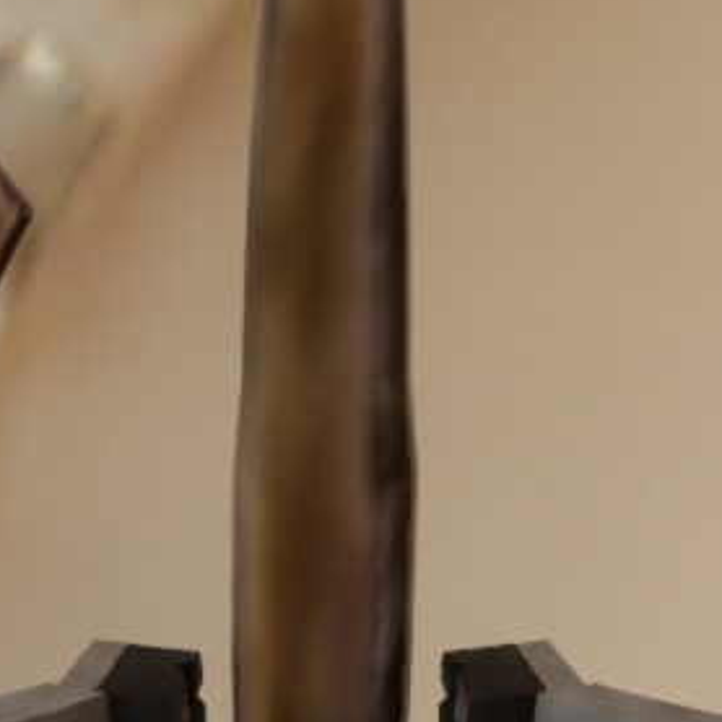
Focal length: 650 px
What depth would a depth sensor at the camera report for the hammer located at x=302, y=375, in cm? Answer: 7.2 centimeters
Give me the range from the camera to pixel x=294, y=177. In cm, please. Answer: 7.1 centimeters
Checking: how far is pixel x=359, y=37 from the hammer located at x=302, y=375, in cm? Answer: 4.1 centimeters
